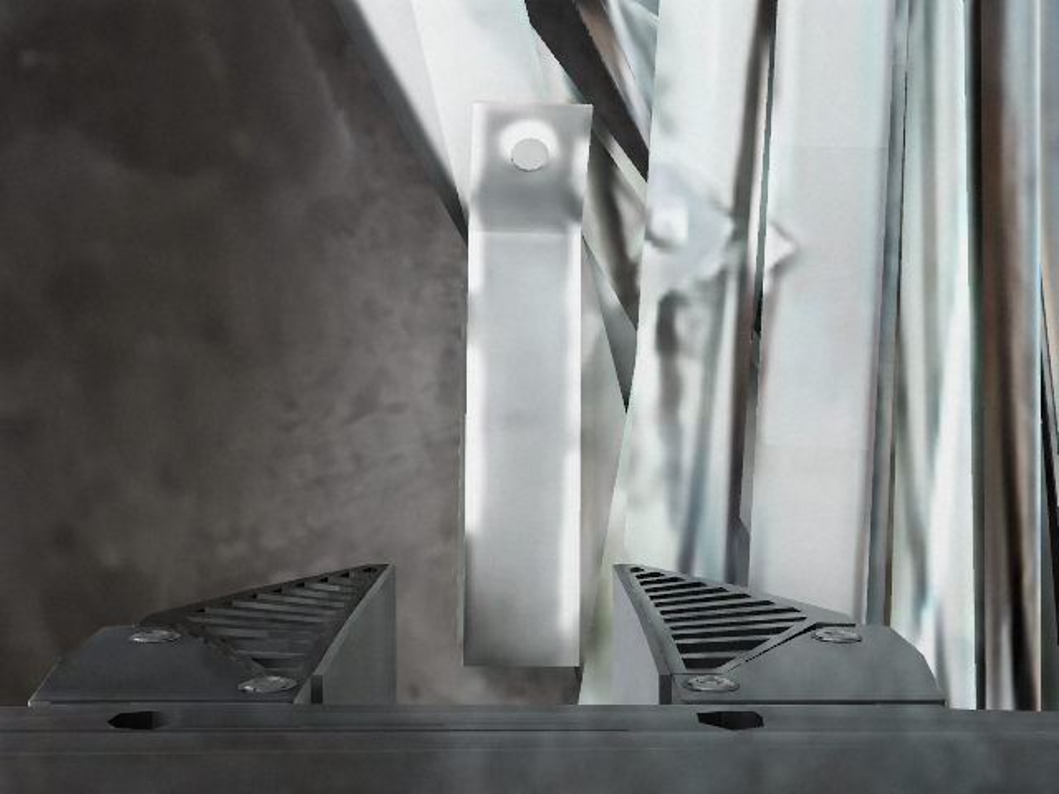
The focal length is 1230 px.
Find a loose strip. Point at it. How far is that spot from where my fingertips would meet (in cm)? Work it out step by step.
Where the fingertips would meet: pixel (504, 654), depth ≈ 18.5 cm
Loose strip: pixel (702, 422), depth ≈ 20.1 cm
Ahead = object depth − fingertip depth = 20.1 − 18.5 = 1.6 cm
Right of the fingertips ≈ 3.2 cm
Down from the fingertips ≈ -3.5 cm
Total distance = √(ahead² + right² + down²) = √(1.6² + 3.2² + (-3.5)²) = 5.0 cm
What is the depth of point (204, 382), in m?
0.24
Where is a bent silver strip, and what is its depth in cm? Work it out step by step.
Location: (540, 541)
Edges: (515, 666), (528, 102)
Span in the image = √((528 − 515)² + (666 − 102)²) = 564 px
Physical span ≈ 8.8 cm
Distance = focal length × physical span / span in the image = 1230 × 8.8 / 564 = 19.2 cm
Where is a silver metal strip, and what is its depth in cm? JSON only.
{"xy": [884, 369], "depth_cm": 19.6}
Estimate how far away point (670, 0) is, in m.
0.20
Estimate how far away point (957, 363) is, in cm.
19.9
